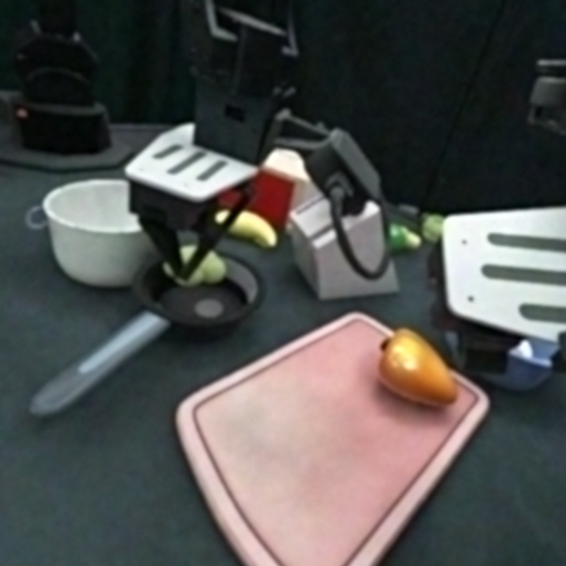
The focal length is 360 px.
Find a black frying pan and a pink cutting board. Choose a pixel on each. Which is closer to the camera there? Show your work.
Black frying pan: at (214, 309), depth ≈ 33.3 cm
Pink cutting board: at (359, 474), depth ≈ 22.7 cm
Compare the depths: 22.7 < 33.3
Answer: pink cutting board
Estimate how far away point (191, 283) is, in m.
0.290
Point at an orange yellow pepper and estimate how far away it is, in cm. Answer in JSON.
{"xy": [418, 379], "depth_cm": 26.6}
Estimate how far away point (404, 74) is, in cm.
69.6
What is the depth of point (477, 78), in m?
0.566
